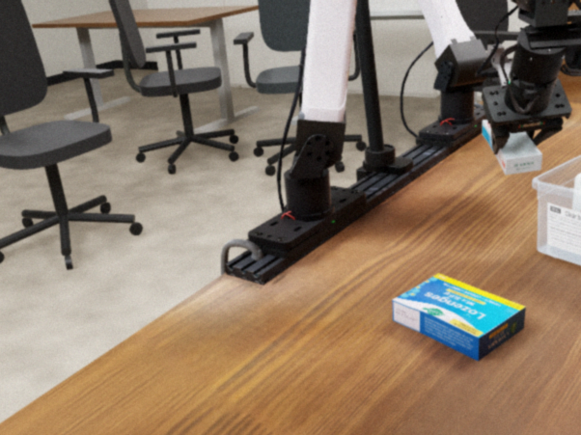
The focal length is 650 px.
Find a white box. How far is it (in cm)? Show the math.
Pixel: (518, 157)
Edges: (495, 156), (538, 149)
Apparent size = √((538 − 495)² + (156 − 149)²) = 44 px
True size ≈ 6.0 cm
Distance = focal length × true size ÷ apparent size = 650 × 6.0 ÷ 44 = 88.6 cm
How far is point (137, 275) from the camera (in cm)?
251.7
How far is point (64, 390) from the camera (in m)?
0.647
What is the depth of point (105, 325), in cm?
219.5
